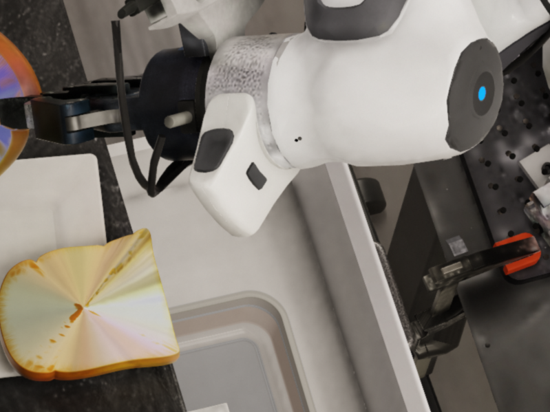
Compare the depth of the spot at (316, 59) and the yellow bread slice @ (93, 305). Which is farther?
The yellow bread slice @ (93, 305)

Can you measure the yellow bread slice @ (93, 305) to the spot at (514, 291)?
Approx. 0.41 metres

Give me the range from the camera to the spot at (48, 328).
Approx. 1.91 metres

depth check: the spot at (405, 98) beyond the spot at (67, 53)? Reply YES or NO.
NO

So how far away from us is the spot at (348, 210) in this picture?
Approx. 2.07 metres

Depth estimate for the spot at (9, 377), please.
Approx. 1.93 metres

